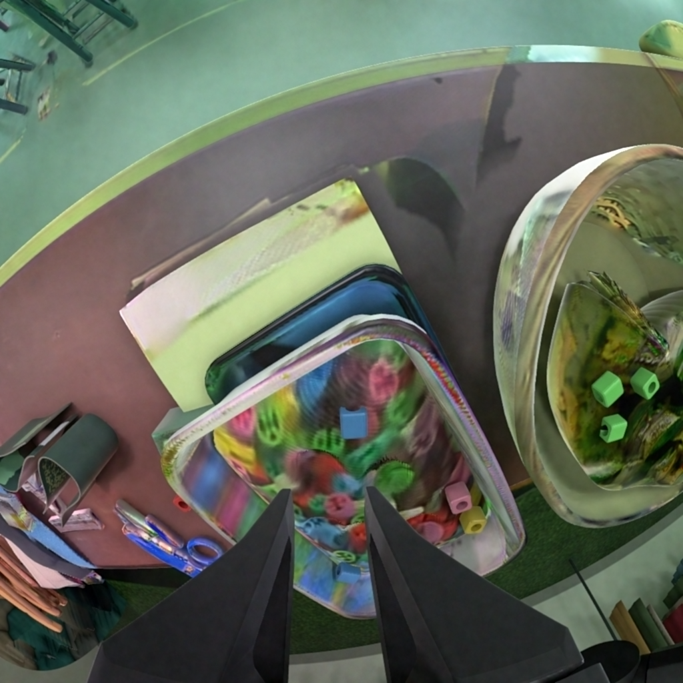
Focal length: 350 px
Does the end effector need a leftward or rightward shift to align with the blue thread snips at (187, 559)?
Left
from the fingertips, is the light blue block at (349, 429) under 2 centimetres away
No
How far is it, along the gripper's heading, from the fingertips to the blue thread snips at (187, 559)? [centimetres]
About 9.1 centimetres
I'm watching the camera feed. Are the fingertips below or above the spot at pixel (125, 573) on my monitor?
Above
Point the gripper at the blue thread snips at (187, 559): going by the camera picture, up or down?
Down
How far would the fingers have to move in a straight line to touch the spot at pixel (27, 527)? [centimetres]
About 34.5 centimetres
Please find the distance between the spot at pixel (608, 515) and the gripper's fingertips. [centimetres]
About 19.5 centimetres
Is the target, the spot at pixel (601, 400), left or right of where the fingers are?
Right
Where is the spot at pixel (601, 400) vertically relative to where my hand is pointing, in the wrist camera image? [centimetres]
1.0 centimetres up
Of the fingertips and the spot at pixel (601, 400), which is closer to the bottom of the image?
The fingertips
